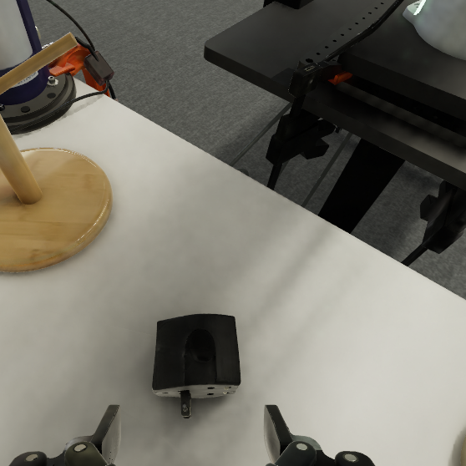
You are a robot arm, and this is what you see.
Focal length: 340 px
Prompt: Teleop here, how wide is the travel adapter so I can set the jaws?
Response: 0.060 m

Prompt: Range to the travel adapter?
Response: 0.236 m

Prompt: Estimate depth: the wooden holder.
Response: 0.340 m

